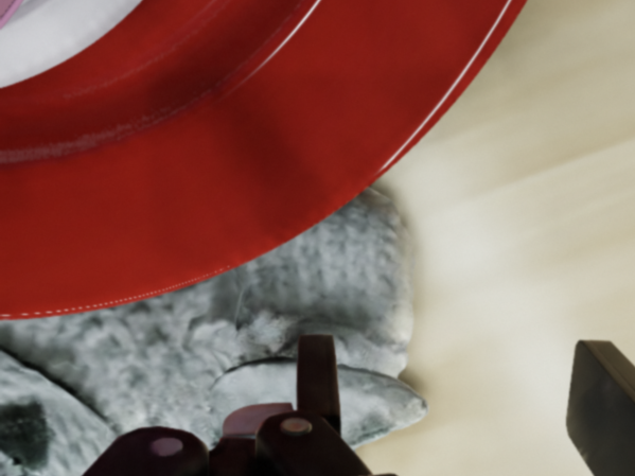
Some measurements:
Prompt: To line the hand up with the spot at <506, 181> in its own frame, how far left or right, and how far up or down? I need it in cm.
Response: Move the gripper 2.3 cm right and 3.1 cm up.

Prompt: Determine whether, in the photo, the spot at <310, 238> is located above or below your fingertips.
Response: The spot at <310, 238> appears above the fingertips in the photo.

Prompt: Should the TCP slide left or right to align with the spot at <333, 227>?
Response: I'd say left.

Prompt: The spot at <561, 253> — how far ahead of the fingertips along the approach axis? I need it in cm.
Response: 5.4 cm in the pointing direction.

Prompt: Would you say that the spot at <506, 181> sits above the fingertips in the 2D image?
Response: Yes.

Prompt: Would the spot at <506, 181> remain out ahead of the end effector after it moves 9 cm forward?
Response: No.

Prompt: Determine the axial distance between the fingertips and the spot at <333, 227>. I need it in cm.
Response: Roughly 4.3 cm ahead of the tips.

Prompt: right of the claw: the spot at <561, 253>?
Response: Yes.

